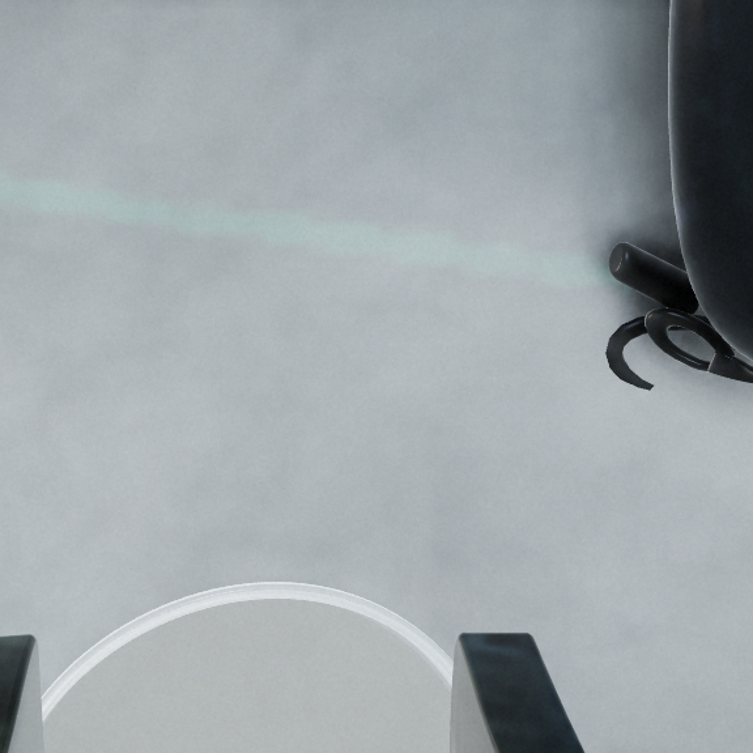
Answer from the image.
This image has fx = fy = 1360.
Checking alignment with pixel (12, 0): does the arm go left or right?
Left.
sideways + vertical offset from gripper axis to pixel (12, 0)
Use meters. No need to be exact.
Left by 0.04 m, up by 0.06 m.
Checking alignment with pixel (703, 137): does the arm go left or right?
Right.
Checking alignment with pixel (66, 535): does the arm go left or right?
Left.
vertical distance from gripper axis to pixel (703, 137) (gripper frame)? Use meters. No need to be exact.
Up by 0.04 m.
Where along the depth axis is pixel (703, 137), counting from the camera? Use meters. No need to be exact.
0.24 m.
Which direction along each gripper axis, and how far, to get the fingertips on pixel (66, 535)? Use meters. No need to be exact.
Left by 0.04 m, down by 0.05 m, forward by 0.14 m.
